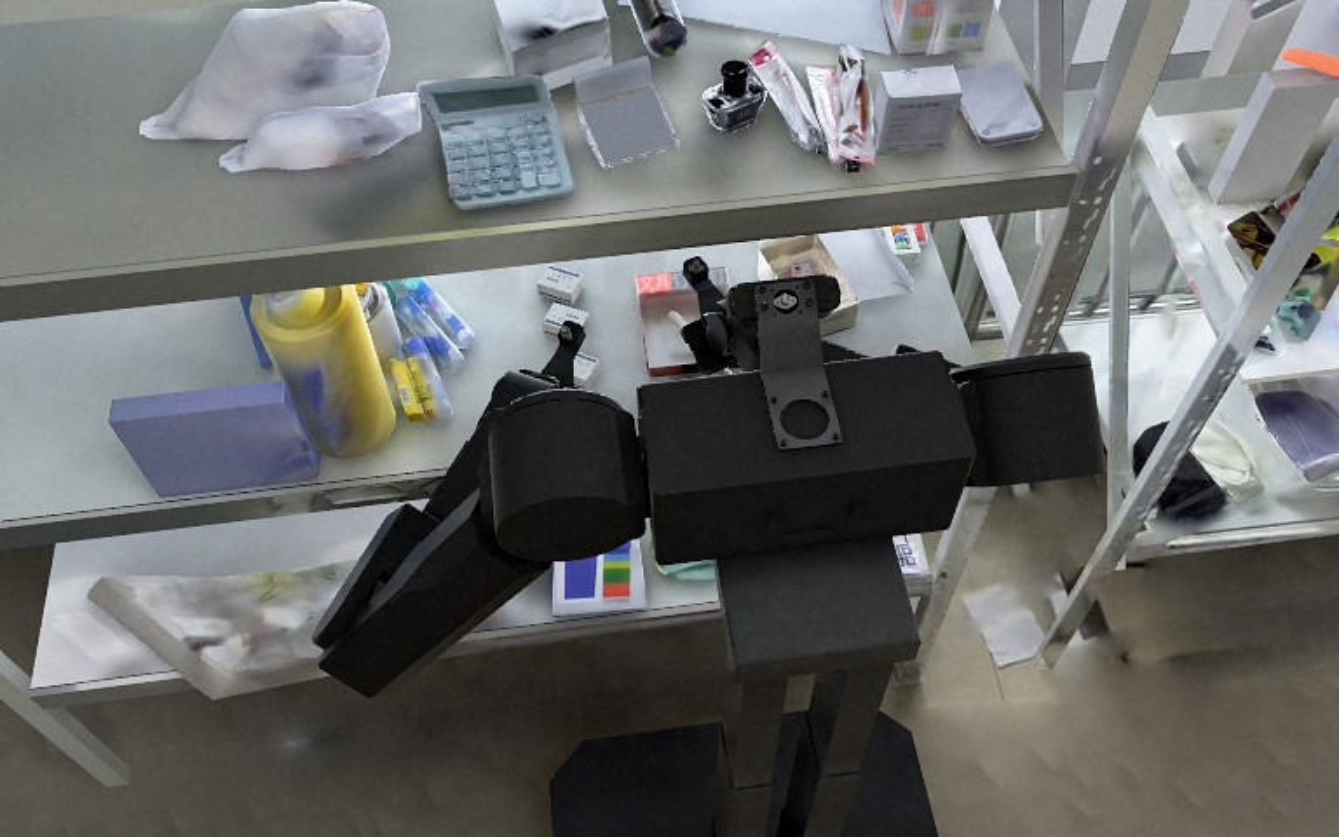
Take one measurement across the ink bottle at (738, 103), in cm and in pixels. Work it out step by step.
True size ≈ 6.5 cm
Edges: (708, 115), (766, 92)
Size in the image = sqrt((766 - 708)^2 + (115 - 92)^2) = 62 px
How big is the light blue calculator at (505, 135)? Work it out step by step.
True size ≈ 12.3 cm
Edges: (443, 151), (559, 123)
Size in the image = sqrt((559 - 443)^2 + (151 - 123)^2) = 119 px
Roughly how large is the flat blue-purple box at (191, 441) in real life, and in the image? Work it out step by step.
True size ≈ 20.7 cm
Edges: (127, 449), (306, 428)
Size in the image = sqrt((306 - 127)^2 + (449 - 428)^2) = 180 px
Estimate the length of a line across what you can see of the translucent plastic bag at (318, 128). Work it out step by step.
True size ≈ 6.1 cm
Edges: (315, 106), (324, 167)
Size in the image = sqrt((324 - 315)^2 + (167 - 106)^2) = 62 px
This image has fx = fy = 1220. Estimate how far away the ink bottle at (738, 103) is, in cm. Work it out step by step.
Depth = focal length * true size / size in the image = 1220 * 6.5 / 62 = 127.9 cm
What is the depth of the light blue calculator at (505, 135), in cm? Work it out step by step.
Depth = focal length * true size / size in the image = 1220 * 12.3 / 119 = 126.1 cm
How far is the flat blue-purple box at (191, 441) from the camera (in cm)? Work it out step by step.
Depth = focal length * true size / size in the image = 1220 * 20.7 / 180 = 140.3 cm
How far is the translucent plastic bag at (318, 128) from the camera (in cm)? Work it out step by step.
Depth = focal length * true size / size in the image = 1220 * 6.1 / 62 = 120.0 cm
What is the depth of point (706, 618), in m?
1.995
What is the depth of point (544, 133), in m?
1.258
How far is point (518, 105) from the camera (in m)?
1.274
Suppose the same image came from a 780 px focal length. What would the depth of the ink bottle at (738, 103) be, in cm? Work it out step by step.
Depth = focal length * true size / size in the image = 780 * 6.5 / 62 = 81.8 cm
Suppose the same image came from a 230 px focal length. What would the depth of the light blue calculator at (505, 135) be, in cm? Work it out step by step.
Depth = focal length * true size / size in the image = 230 * 12.3 / 119 = 23.8 cm
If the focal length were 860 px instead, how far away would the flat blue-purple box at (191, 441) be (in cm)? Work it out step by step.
Depth = focal length * true size / size in the image = 860 * 20.7 / 180 = 98.9 cm
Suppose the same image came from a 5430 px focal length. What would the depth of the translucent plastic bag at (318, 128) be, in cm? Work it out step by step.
Depth = focal length * true size / size in the image = 5430 * 6.1 / 62 = 534.2 cm
